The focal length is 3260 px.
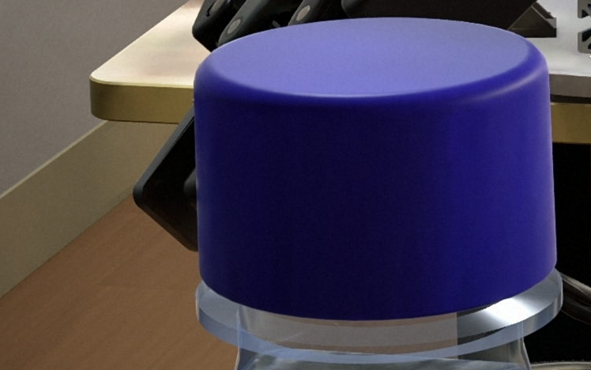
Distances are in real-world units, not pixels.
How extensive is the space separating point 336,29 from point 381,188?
0.026 metres

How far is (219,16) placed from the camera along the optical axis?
2.352 ft

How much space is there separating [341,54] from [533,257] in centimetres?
2.4

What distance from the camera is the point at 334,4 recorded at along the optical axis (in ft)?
2.196

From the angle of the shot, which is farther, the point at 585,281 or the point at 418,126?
the point at 585,281

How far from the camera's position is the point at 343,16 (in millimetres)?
671

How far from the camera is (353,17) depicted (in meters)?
0.655

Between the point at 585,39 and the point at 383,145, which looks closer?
the point at 383,145

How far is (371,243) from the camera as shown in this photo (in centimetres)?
26.8

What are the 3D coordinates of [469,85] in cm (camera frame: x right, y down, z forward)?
(1.4, -0.8, 26.8)

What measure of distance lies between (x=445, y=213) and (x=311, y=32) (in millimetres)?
27

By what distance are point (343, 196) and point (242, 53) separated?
0.067 ft

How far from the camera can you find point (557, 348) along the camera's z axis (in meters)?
1.525

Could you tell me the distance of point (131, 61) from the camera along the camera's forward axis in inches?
59.77

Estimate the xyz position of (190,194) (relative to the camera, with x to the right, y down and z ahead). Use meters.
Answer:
(-0.021, 0.002, 0.664)

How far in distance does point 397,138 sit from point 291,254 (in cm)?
1.4

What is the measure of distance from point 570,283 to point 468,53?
0.636 meters

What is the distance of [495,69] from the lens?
0.272 m

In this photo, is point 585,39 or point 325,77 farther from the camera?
point 585,39

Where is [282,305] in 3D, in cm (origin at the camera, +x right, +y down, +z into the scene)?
(-0.1, 1.0, 27.2)

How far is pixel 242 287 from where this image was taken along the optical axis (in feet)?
0.899
